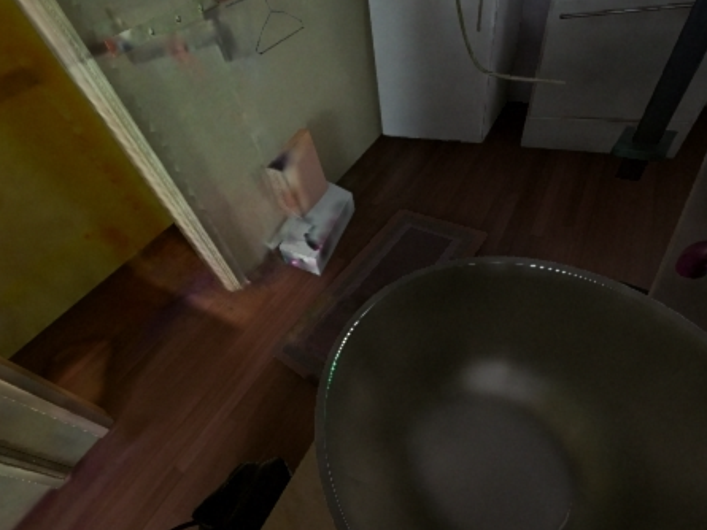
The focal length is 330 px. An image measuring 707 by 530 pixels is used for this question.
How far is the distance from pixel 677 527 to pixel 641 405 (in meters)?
0.075

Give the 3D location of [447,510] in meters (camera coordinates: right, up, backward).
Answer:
(0.077, -0.210, -0.280)

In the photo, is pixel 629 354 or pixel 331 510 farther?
pixel 629 354

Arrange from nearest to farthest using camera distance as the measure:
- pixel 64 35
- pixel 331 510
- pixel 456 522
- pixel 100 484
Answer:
pixel 331 510 → pixel 456 522 → pixel 64 35 → pixel 100 484

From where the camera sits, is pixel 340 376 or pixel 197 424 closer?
pixel 340 376

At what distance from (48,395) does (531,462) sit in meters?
1.548

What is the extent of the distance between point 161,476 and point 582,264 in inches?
77.43

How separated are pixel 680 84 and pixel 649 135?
87 mm

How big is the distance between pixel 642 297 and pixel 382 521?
244mm

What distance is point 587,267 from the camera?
5.091 ft

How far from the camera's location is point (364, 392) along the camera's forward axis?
11.65 inches

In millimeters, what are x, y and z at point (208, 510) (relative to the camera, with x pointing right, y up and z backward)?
(-458, -767, -969)

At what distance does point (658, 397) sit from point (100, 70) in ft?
4.826

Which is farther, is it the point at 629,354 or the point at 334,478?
the point at 629,354

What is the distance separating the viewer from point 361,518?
0.684 feet

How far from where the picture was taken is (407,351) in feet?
1.093

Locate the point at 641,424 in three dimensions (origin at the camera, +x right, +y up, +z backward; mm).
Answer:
(215, -122, -263)

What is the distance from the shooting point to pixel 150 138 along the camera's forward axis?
122.0cm

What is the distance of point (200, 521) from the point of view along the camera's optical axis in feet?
3.048

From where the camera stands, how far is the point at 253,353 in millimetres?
1501

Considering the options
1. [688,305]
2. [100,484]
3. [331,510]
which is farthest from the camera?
[100,484]

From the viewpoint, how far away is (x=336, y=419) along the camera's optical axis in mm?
239

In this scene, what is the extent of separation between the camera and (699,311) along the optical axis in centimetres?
44.7
